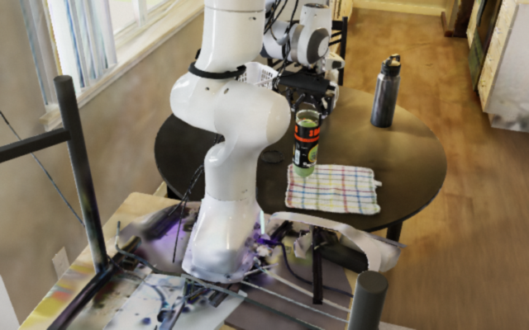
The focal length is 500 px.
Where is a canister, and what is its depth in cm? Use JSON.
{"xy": [303, 161], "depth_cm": 152.8}
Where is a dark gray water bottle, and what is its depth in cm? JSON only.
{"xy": [387, 100], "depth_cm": 187.2}
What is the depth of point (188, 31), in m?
2.739
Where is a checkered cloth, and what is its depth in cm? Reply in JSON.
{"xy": [307, 194], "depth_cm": 156.6}
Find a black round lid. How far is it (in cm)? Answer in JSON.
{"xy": [274, 157], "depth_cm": 174.0}
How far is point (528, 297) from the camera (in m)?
2.242
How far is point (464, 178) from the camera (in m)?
3.015
